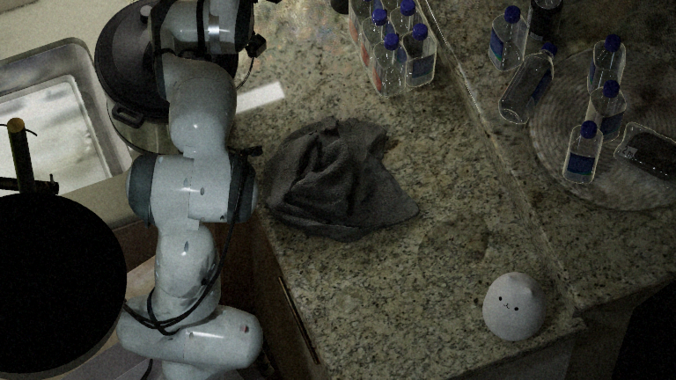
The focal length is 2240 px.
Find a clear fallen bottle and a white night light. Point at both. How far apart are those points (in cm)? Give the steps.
Clear fallen bottle: pixel (528, 83), depth ≈ 439.4 cm
White night light: pixel (520, 300), depth ≈ 422.7 cm
Gap across the image ≈ 42.0 cm
Depth gap = 439.4 - 422.7 = 16.7 cm
Total distance = √(gap across the image² + depth gap²) = √(42.0² + 16.7²) = 45.2 cm
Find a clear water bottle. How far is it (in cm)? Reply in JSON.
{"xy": [585, 157], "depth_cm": 425.5}
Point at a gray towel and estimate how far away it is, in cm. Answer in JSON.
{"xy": [317, 187], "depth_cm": 436.7}
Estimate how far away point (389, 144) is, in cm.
453.3
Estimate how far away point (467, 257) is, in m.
4.42
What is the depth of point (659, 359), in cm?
525.3
